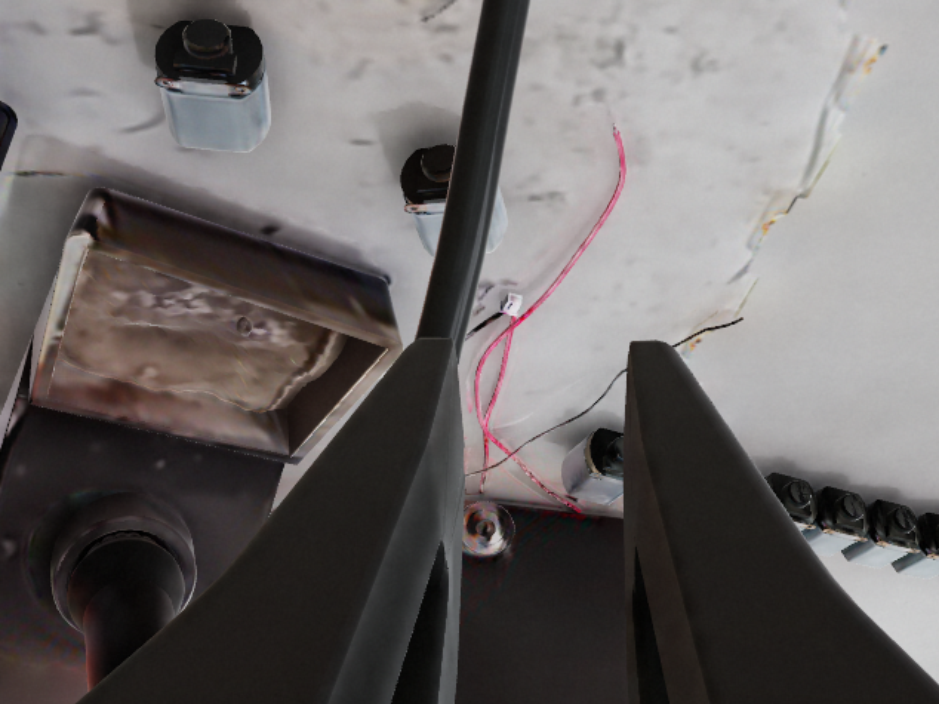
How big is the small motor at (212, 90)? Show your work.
True span ≈ 2.5 cm
Opposite edges: (212, 19), (212, 149)
Span in the image = 149 − 19 = 130 px
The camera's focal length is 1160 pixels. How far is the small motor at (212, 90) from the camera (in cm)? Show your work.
Distance from the camera = focal length × true span ÷ span in the image = 1160 × 2.5 ÷ 130 = 22.3 cm
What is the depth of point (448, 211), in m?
0.124
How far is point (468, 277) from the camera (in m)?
0.124
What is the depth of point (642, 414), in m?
0.073
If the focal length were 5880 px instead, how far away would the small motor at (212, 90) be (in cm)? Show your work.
Distance from the camera = focal length × true span ÷ span in the image = 5880 × 2.5 ÷ 130 = 113.1 cm
